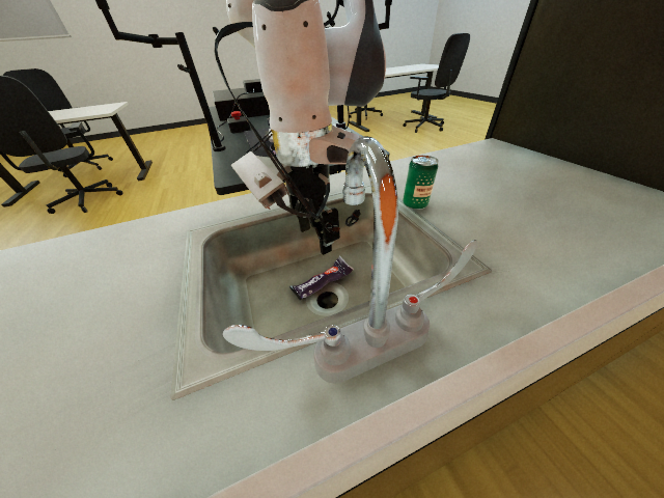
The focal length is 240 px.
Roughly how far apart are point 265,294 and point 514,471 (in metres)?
1.062

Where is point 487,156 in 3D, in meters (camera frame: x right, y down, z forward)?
(0.475, -0.284, 0.749)

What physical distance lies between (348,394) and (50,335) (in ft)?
1.438

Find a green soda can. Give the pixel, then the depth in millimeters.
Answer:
(418, 166), 486 millimeters

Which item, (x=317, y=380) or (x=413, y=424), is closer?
(x=413, y=424)

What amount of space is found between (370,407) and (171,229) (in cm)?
53.7

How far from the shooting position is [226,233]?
1.787 feet

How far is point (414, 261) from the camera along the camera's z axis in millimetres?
539

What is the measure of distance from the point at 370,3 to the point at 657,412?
1.647 metres

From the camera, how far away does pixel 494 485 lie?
81.7 cm

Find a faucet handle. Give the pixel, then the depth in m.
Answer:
[244, 336], 0.232 m

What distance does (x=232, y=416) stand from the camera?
0.264 meters

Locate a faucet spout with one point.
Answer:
[382,238]

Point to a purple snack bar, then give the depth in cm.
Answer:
[302, 291], 51.5 cm

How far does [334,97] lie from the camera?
372mm

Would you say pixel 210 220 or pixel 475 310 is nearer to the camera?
pixel 475 310

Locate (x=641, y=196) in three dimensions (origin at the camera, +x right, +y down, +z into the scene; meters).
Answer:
(0.673, -0.114, 0.532)

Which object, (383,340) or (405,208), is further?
(405,208)

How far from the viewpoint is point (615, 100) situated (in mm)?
569

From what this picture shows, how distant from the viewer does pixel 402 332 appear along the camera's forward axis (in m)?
0.299

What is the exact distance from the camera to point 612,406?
3.155 ft
